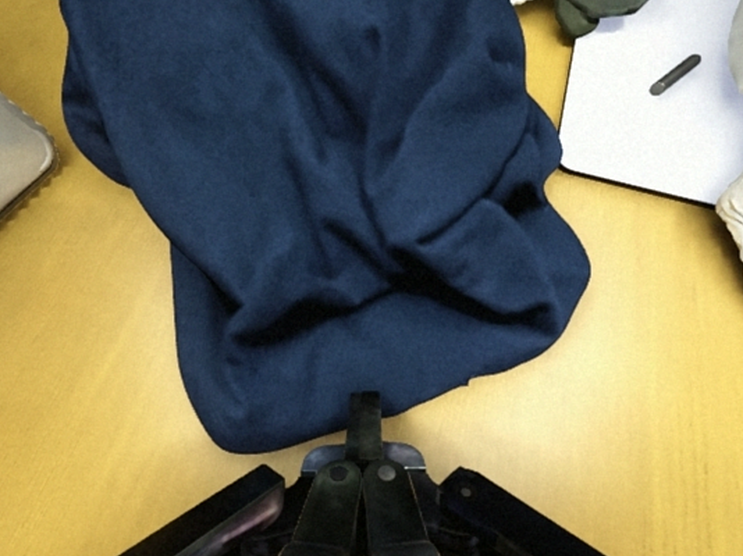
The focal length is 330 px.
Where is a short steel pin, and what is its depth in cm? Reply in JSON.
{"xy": [689, 63], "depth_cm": 17.8}
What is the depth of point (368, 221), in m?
0.124
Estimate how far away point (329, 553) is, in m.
0.060
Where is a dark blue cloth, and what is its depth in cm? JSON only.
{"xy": [228, 31], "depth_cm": 12.6}
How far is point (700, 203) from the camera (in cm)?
16.0
